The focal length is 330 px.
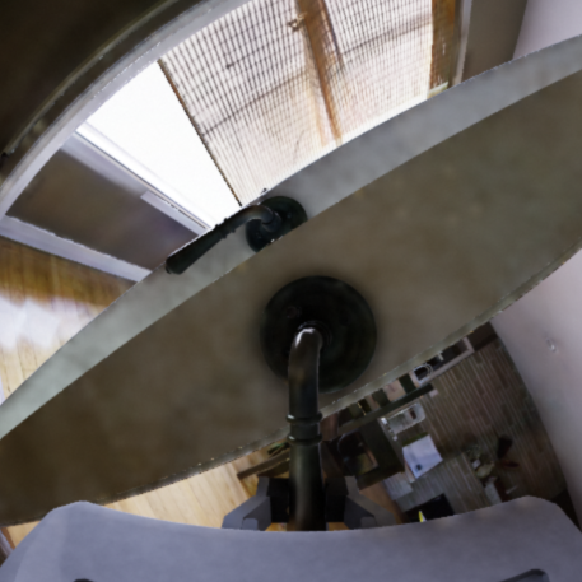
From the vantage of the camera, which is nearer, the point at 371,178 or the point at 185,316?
the point at 185,316

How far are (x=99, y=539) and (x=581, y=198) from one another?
311 mm

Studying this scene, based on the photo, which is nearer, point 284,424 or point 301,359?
point 301,359

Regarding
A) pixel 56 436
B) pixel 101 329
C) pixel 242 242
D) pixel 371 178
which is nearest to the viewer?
pixel 56 436

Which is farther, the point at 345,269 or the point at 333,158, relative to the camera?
the point at 333,158

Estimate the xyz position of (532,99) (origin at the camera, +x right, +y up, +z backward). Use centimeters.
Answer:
(17.2, 13.6, -16.6)

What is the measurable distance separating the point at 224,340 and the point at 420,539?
15.6cm

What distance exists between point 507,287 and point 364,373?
0.10m

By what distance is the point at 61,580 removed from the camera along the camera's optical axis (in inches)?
2.21

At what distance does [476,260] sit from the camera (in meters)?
0.18

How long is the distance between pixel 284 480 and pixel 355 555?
6.3 centimetres

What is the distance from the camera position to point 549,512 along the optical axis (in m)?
0.08

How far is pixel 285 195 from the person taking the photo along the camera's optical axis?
13.70 inches

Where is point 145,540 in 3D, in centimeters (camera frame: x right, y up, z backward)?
(-4.9, -8.4, -8.3)

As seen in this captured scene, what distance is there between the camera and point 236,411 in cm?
20.2

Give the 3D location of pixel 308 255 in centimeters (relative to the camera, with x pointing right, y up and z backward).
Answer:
(1.0, 2.1, -19.6)

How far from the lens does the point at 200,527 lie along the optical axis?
9.5cm

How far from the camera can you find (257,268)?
202 mm

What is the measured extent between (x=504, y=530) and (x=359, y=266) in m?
0.15

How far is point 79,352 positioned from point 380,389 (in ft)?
1.34

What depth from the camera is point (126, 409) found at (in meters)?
0.22

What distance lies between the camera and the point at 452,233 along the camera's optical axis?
0.587ft

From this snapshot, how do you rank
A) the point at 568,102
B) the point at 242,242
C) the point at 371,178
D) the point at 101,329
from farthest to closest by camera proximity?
the point at 101,329 > the point at 242,242 > the point at 371,178 > the point at 568,102
